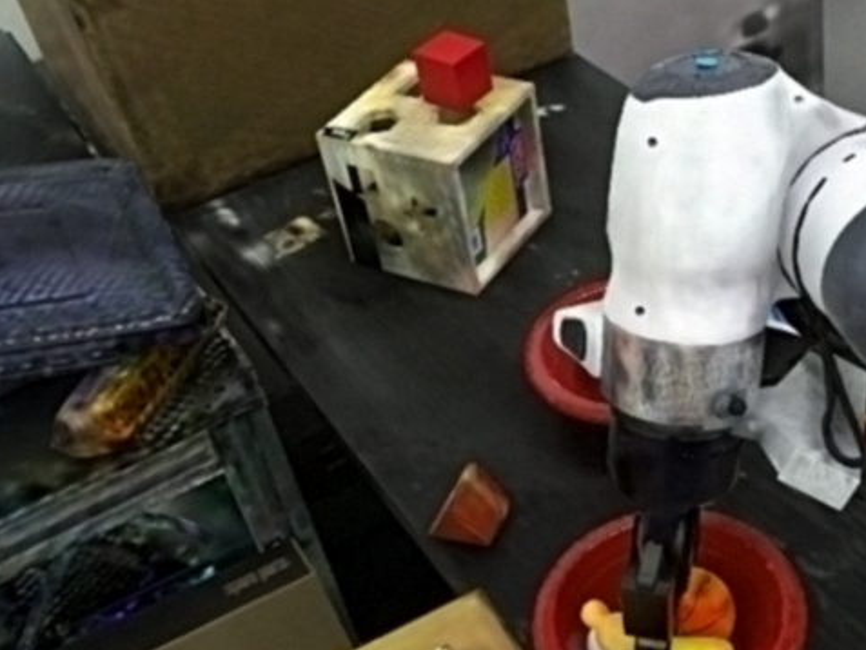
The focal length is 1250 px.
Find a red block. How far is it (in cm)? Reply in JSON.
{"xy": [465, 64], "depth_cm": 108.6}
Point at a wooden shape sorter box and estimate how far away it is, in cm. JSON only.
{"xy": [496, 207], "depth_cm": 116.4}
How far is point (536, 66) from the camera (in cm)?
143.2
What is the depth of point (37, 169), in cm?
113.4
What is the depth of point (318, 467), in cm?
204.1
